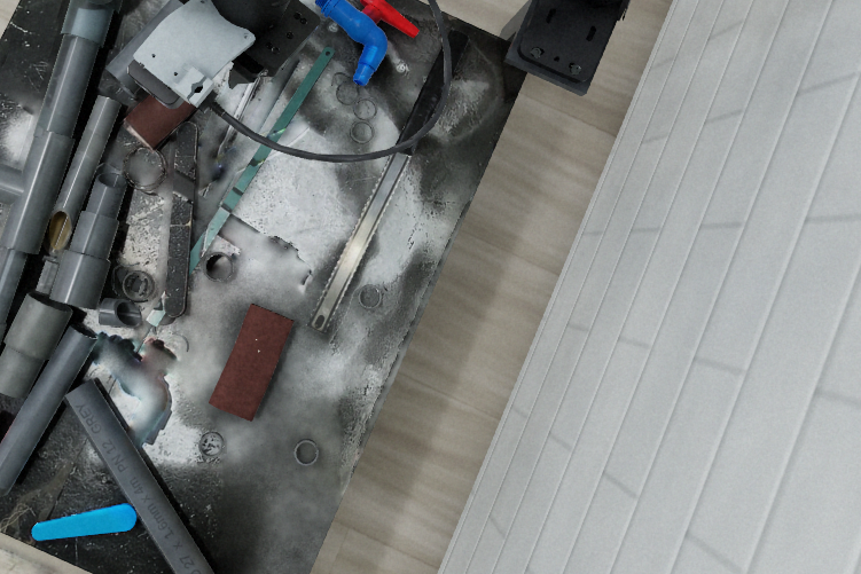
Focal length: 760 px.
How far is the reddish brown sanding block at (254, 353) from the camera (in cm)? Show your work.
Real span ≈ 9.5 cm
Endpoints: (229, 413), (273, 311)
Span in the image = √((273 - 229)² + (413 - 311)²) = 111 px
Depth = focal length × real span / span in the image = 760 × 9.5 / 111 = 65.0 cm
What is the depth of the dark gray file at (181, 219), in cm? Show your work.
Real span ≈ 17.8 cm
Endpoints: (174, 317), (189, 121)
Span in the image = √((189 - 174)² + (317 - 121)²) = 197 px
Depth = focal length × real span / span in the image = 760 × 17.8 / 197 = 68.7 cm
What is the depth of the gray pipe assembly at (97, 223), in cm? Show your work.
Real span ≈ 12.6 cm
Endpoints: (72, 305), (114, 173)
Span in the image = √((114 - 72)² + (305 - 173)²) = 139 px
Depth = focal length × real span / span in the image = 760 × 12.6 / 139 = 68.9 cm
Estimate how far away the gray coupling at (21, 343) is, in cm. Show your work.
Real span ≈ 4.2 cm
Endpoints: (5, 335), (50, 357)
Span in the image = √((50 - 5)² + (357 - 335)²) = 50 px
Depth = focal length × real span / span in the image = 760 × 4.2 / 50 = 63.8 cm
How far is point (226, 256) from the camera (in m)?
0.681
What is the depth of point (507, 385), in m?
0.948
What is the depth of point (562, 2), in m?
0.693
